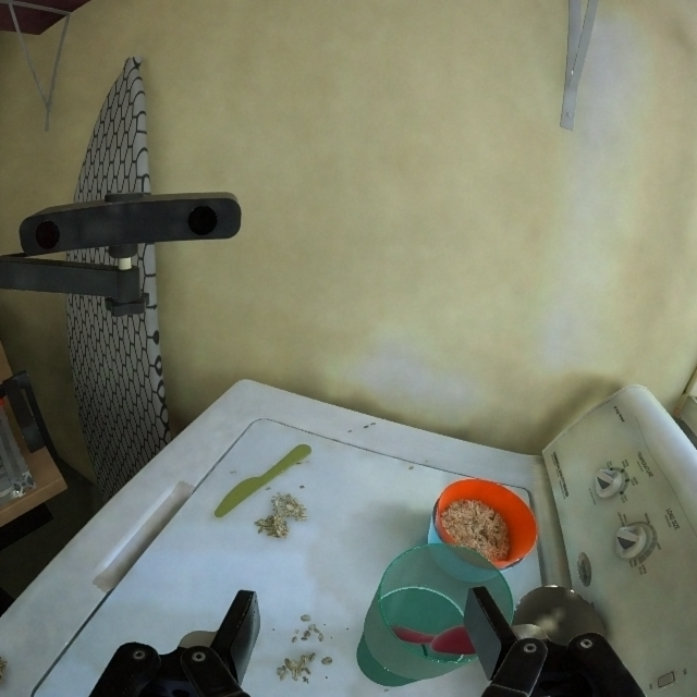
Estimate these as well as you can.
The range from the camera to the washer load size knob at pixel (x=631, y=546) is 23.8cm.
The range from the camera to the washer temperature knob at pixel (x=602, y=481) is 33.1cm.
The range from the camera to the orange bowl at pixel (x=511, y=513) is 35.2cm.
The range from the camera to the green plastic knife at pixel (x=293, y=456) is 44.8cm.
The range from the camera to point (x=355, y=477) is 44.0cm.
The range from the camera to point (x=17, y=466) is 35.3cm.
